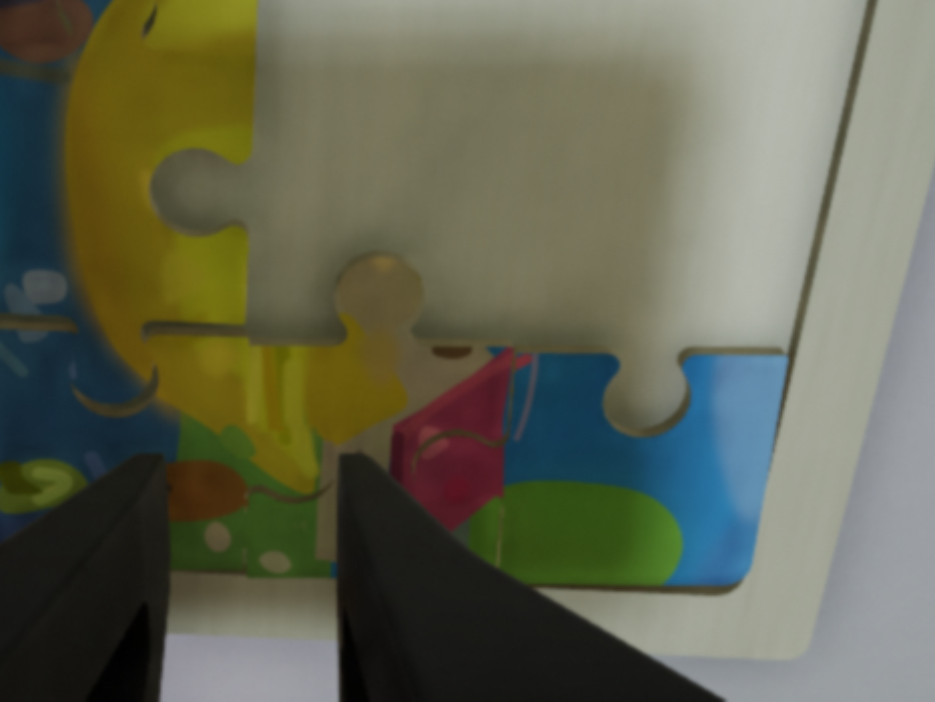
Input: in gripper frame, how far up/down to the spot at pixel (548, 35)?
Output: up 4.2 cm
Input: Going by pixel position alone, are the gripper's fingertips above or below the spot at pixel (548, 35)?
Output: below
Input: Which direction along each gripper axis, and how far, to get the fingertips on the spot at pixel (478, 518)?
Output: right 2.5 cm / down 1.3 cm / forward 1.7 cm
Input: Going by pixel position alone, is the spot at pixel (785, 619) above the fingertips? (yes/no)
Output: no
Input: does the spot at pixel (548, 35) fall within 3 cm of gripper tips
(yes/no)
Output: no
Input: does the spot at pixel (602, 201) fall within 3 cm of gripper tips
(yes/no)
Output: no
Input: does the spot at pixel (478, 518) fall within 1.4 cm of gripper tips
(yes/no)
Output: no
